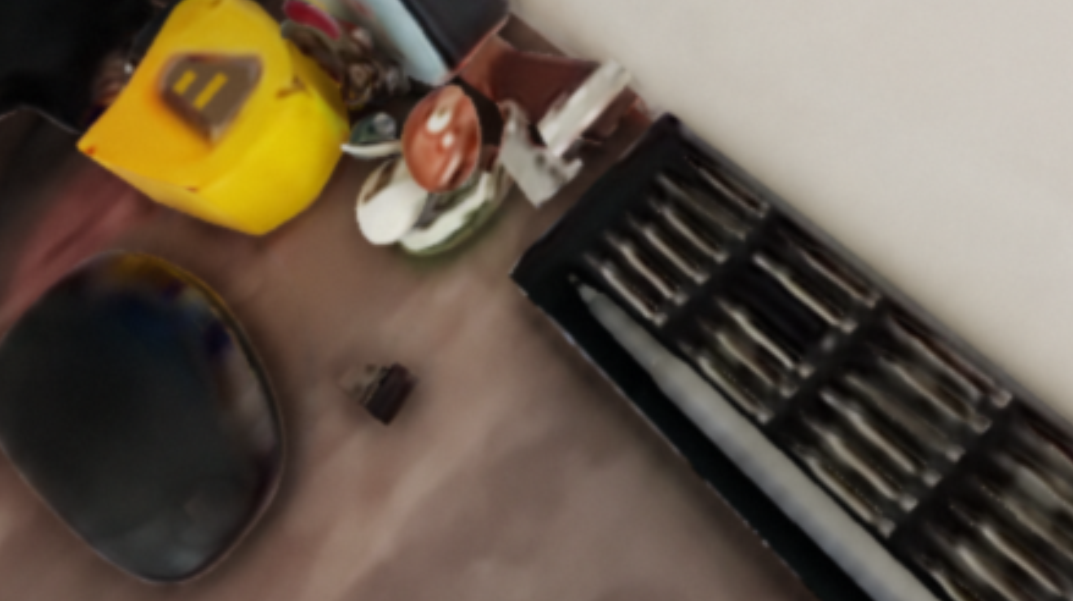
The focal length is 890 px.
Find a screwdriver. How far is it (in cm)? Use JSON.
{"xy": [817, 519], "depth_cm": 18.9}
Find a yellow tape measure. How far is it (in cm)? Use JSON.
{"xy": [169, 133], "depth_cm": 26.3}
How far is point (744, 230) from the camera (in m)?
0.221
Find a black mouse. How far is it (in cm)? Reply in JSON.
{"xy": [138, 440], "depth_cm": 23.1}
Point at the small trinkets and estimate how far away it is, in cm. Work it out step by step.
Pixel: (441, 177)
Edges: (359, 221), (612, 58)
Apparent size = √((612 - 359)² + (221 - 58)²) = 301 px
Physical size ≈ 8.3 cm
Distance from the camera = focal length · physical size / apparent size = 890 · 8.3 / 301 = 24.5 cm
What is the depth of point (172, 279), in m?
0.260
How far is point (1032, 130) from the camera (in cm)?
12.4
